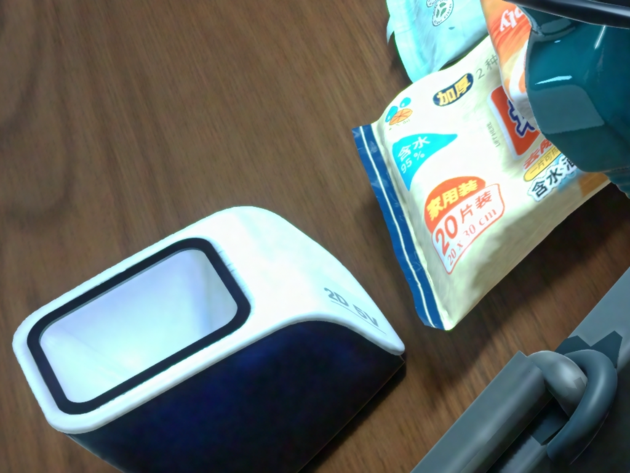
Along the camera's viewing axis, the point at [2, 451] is 110 cm out.
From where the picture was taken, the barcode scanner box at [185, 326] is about 97 cm away.
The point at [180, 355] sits 91 cm from the camera.
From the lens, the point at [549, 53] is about 75 cm away.
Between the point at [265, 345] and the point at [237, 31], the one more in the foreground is the point at [265, 345].
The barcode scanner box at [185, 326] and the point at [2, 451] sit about 17 cm from each other.
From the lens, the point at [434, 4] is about 102 cm away.
